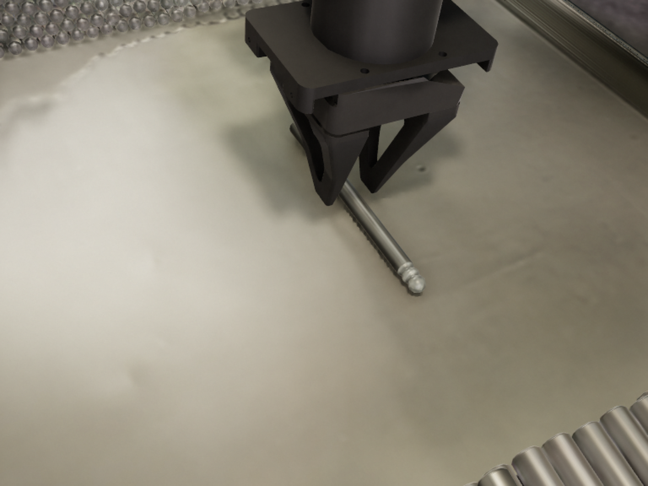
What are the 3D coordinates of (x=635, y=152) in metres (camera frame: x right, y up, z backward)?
(0.182, 0.053, -0.452)

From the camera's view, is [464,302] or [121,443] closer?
[121,443]

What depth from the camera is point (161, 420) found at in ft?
1.116

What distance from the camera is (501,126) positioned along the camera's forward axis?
473 mm

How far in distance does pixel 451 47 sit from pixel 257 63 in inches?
8.06

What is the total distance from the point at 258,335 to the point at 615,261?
18.8cm

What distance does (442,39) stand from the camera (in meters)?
0.353

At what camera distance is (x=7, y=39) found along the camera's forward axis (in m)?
0.513

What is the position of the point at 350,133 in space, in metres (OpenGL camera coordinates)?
(0.012, 0.049, -0.345)

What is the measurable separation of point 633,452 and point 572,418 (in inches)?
4.77

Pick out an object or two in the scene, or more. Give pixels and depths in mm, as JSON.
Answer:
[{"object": "metallic rod", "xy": [372, 224], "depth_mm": 409}]

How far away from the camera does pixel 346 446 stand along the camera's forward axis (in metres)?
0.334

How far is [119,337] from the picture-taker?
36.9cm

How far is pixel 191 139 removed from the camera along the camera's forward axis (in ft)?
1.543

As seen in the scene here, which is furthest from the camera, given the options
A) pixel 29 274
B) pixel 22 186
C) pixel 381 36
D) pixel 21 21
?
pixel 21 21

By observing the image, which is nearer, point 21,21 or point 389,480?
point 389,480

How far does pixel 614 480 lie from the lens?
0.719 ft

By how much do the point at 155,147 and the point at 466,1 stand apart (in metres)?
0.254
